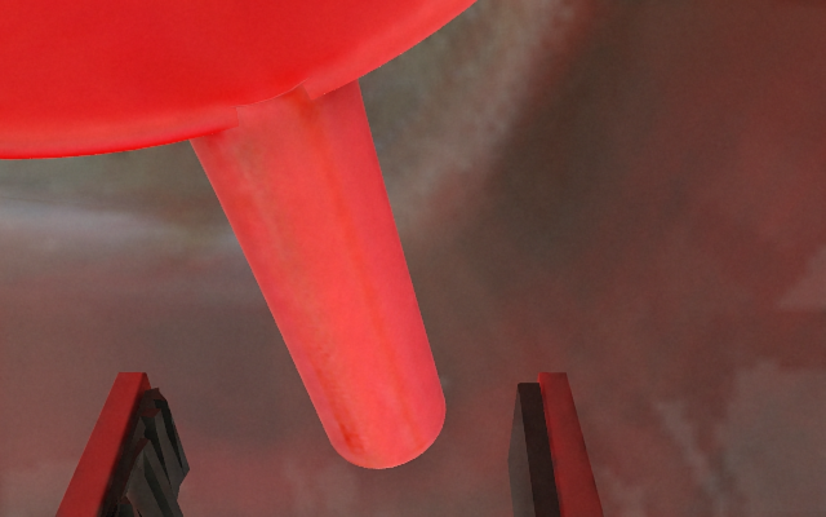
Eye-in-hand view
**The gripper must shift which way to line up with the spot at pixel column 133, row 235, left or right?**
left

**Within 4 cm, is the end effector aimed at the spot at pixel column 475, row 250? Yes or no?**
no

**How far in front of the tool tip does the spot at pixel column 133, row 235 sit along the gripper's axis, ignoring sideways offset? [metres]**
about 0.123 m

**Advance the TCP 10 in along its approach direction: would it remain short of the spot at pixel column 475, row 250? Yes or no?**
no

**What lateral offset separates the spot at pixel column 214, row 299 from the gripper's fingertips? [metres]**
left: 0.056 m

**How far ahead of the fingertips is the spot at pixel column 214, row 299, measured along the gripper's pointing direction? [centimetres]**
about 11.7 cm

